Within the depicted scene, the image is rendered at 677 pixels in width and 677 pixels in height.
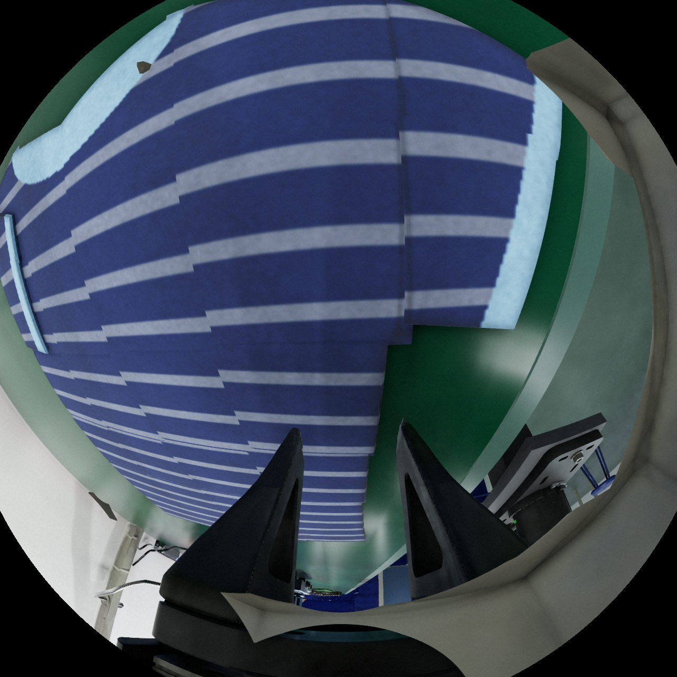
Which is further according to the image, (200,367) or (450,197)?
(200,367)

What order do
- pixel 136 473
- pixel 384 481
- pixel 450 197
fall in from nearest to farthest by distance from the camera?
pixel 450 197
pixel 384 481
pixel 136 473

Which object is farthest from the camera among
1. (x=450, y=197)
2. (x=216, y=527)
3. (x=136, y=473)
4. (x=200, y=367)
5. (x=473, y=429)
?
(x=136, y=473)

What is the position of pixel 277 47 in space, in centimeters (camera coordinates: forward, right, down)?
(4.2, -1.8, -8.8)

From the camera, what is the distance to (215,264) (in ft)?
0.268

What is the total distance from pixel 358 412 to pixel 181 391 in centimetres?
9.1

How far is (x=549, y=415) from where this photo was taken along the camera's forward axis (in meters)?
1.261

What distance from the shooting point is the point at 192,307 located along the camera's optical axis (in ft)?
0.298

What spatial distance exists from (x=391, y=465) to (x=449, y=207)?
14.8 cm

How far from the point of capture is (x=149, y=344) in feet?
0.334

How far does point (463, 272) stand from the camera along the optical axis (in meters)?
0.080

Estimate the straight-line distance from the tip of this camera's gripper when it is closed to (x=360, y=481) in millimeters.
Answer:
77

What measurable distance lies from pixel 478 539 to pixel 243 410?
11.3 centimetres

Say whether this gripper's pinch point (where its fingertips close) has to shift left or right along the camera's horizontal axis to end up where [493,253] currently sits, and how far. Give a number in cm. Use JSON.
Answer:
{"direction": "right", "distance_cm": 4.8}

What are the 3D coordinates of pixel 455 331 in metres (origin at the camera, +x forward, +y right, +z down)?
(0.099, 0.047, -0.003)

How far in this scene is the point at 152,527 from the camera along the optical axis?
1.410ft

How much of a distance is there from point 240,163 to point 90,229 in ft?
0.261

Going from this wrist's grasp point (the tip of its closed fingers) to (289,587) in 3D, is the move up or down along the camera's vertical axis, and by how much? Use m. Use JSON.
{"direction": "down", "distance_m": 0.046}

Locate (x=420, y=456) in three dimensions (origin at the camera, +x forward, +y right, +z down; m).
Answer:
(0.075, 0.026, 0.038)

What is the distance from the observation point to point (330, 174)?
6.6cm

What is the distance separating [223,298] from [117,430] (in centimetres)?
17.9

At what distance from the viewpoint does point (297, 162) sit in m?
0.064

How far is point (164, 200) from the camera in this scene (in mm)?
68

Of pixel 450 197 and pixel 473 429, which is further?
pixel 473 429

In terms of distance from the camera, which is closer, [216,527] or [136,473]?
[216,527]

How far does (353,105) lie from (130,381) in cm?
16.7

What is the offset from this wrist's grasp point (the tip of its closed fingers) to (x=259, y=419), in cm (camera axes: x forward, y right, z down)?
(2.3, -4.5, 0.2)
